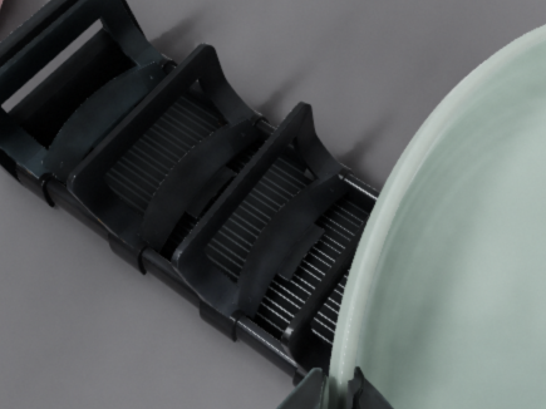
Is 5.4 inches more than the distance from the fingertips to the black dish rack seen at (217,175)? no
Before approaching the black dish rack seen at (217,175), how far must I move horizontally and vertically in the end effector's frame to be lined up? 2.7 inches to the left, then 0.6 inches down
